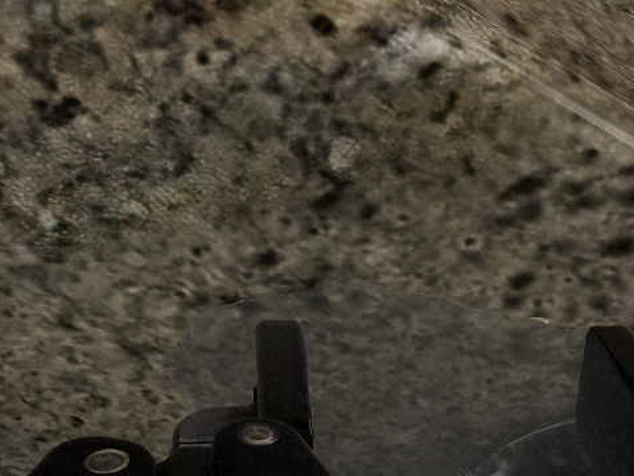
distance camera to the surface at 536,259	33.6 centimetres
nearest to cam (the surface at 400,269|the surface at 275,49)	the surface at 275,49
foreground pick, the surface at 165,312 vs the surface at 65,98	the surface at 65,98
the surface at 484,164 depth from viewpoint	30.7 centimetres
